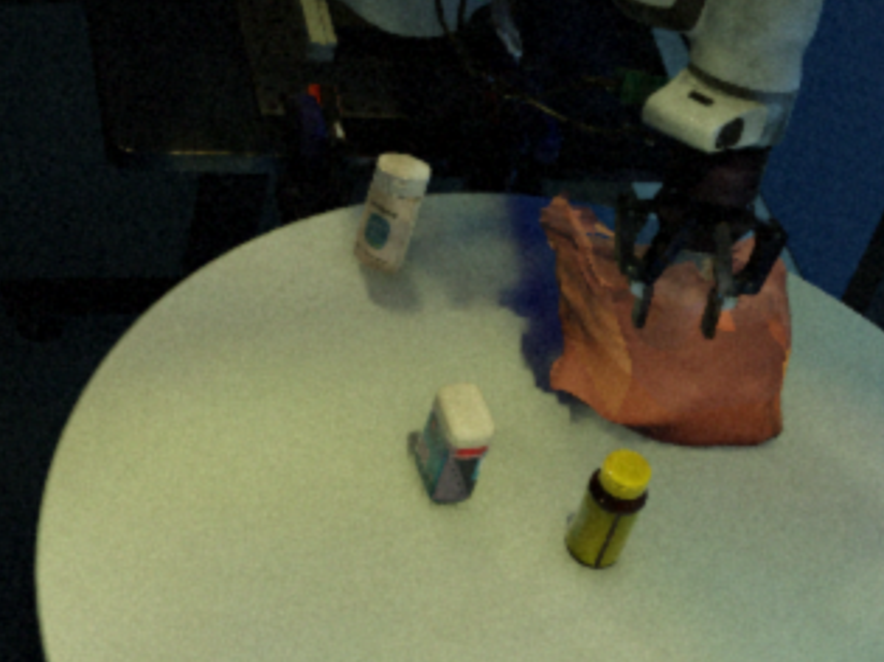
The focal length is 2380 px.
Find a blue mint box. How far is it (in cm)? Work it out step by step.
Position in the image: (453, 410)
Opposite edges: (433, 502), (475, 384)
Span in the image = √((475 - 433)² + (502 - 384)²) = 125 px
Actual span ≈ 10.6 cm
Distance from the camera = focal length · actual span / span in the image = 2380 · 10.6 / 125 = 201.8 cm
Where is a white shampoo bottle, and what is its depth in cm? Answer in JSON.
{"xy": [391, 242], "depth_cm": 209.8}
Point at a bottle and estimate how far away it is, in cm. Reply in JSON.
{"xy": [601, 545], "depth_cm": 194.2}
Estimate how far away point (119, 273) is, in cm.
344.9
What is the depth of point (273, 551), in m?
1.882
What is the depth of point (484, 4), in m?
2.477
